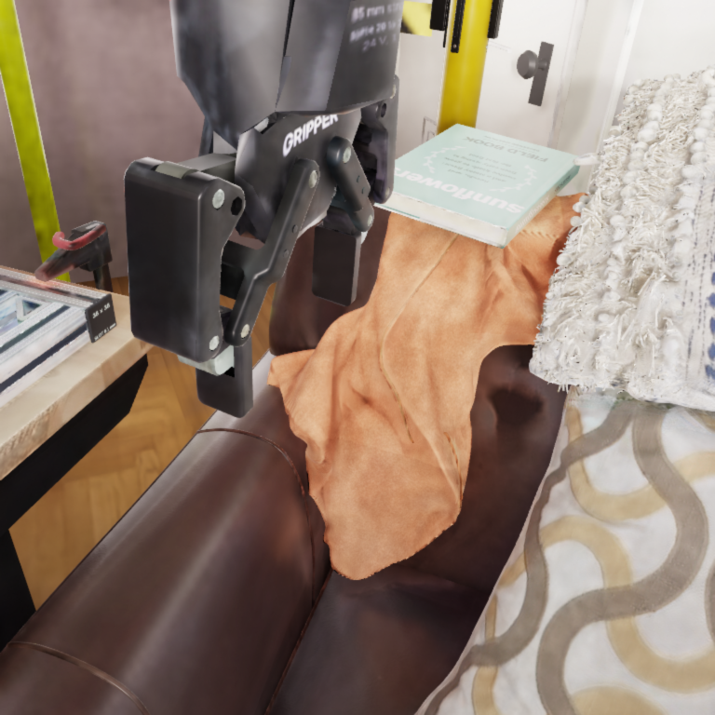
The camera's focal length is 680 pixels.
Between the spot at pixel (48, 474) and the green book at (439, 183), the distance is 46.9 cm.
The spot at pixel (384, 356) lies at roughly 68.0 cm from the camera.
Checking the green book at (439, 183) against the spot at pixel (601, 637), the one with less depth is the spot at pixel (601, 637).
Behind the spot at pixel (331, 60), at a greater camera distance, sits the spot at pixel (640, 42), by 104.7 cm.
The depth of the spot at pixel (48, 474) is 62.6 cm.
Of the spot at pixel (374, 346) and the spot at pixel (104, 575), nearest the camera position is the spot at pixel (104, 575).
